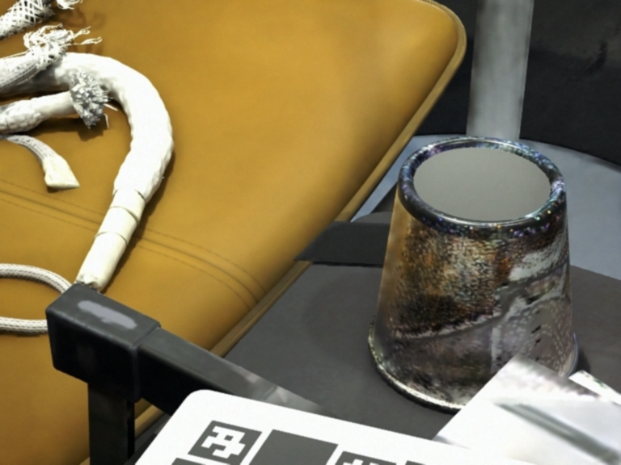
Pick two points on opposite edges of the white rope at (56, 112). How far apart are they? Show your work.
Real size ≈ 4.5 cm
Endpoints: (18, 131), (103, 90)
Apparent size = √((103 - 18)² + (131 - 90)²) = 94 px
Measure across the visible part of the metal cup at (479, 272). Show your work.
Real size ≈ 6.1 cm
Endpoints: (380, 280), (569, 265)
Apparent size = √((569 - 380)² + (280 - 265)²) = 190 px
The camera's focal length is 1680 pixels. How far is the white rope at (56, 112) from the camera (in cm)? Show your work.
Distance = focal length × real size / apparent size = 1680 × 4.5 / 94 = 80.4 cm
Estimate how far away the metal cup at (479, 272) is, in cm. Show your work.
Distance = focal length × real size / apparent size = 1680 × 6.1 / 190 = 53.9 cm
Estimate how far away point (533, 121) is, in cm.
216.9
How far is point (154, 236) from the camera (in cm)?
73.3
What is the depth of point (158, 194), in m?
0.759
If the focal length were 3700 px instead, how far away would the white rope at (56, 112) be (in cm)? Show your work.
Distance = focal length × real size / apparent size = 3700 × 4.5 / 94 = 177.1 cm
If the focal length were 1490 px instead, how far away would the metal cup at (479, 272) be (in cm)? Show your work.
Distance = focal length × real size / apparent size = 1490 × 6.1 / 190 = 47.8 cm
